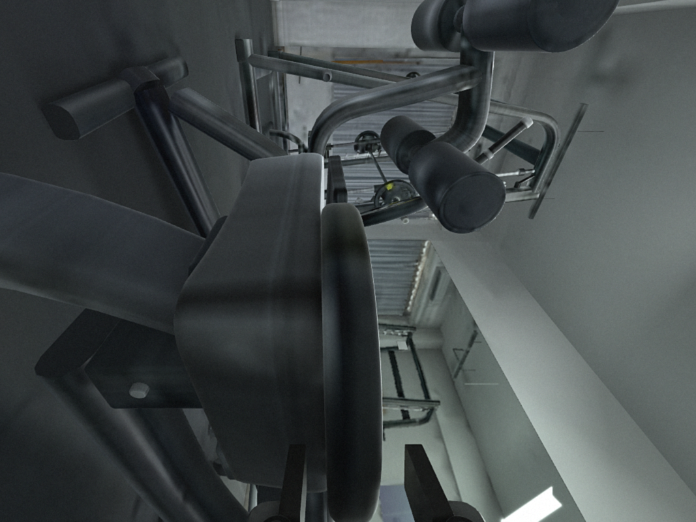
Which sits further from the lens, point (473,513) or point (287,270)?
Point (287,270)
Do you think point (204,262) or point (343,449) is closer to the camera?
Point (343,449)
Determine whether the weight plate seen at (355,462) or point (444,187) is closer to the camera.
The weight plate seen at (355,462)
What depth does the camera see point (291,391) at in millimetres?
About 165 mm
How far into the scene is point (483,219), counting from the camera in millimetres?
About 699 mm
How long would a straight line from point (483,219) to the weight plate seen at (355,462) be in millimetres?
About 668 mm
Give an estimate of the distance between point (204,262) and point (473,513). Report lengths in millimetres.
About 177 mm
